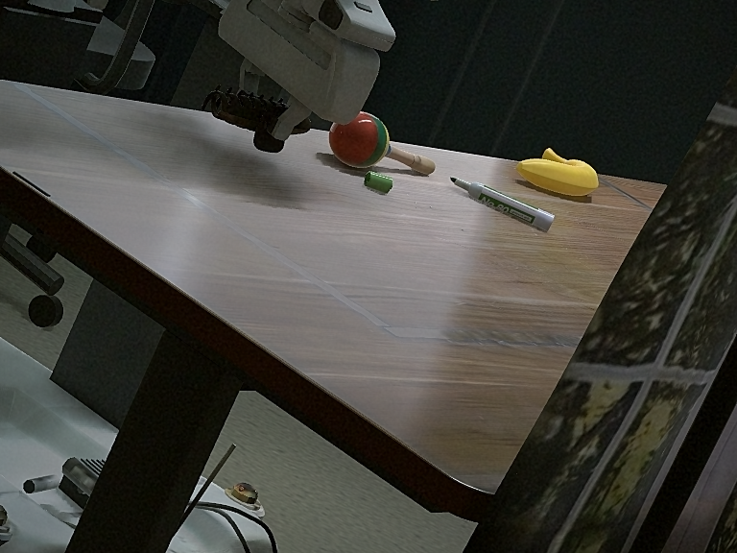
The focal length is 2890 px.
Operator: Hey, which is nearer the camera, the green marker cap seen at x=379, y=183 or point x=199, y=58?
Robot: The green marker cap seen at x=379, y=183
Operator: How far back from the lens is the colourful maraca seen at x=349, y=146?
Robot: 2.91m
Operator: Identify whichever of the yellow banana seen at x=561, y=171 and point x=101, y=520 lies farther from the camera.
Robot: The yellow banana seen at x=561, y=171
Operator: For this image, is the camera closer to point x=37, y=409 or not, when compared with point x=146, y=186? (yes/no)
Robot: No
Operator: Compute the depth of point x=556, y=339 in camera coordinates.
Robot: 2.63m
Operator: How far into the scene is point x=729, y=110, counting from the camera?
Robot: 2.02m
